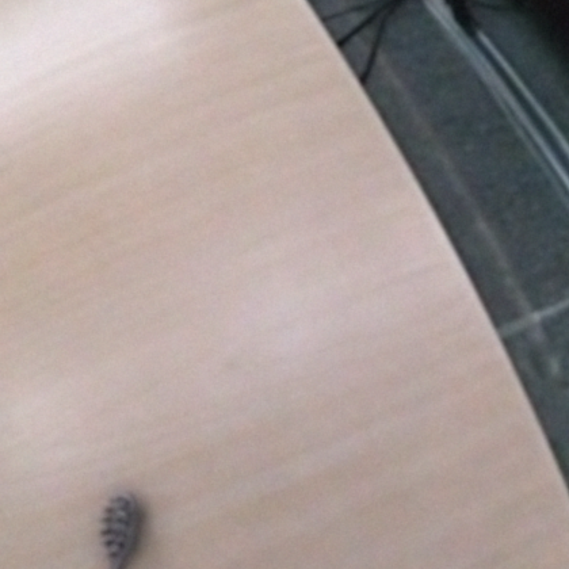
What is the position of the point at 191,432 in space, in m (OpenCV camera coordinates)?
(-0.044, 0.068, 0.262)

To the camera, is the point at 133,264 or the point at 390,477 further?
the point at 133,264

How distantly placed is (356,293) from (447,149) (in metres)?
0.788

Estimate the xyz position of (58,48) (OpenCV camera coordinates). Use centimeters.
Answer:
(-14.8, -16.0, 34.5)

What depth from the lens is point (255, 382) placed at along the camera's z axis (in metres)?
0.268

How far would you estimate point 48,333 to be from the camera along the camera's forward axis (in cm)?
28.0

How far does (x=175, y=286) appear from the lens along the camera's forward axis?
0.937ft

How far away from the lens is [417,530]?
0.243 m

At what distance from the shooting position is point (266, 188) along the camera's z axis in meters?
0.302

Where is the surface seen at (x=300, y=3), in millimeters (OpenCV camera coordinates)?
(6, -183, 348)

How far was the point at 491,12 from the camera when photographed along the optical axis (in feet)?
3.629

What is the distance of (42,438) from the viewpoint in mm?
263

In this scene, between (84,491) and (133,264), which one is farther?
(133,264)

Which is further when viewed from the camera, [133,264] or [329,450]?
[133,264]

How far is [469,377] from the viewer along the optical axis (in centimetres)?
26.6

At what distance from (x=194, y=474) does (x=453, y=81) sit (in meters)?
0.986

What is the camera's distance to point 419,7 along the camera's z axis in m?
1.108

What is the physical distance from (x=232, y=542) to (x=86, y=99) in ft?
0.863

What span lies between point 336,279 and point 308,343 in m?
0.035

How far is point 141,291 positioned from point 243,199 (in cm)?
7.0
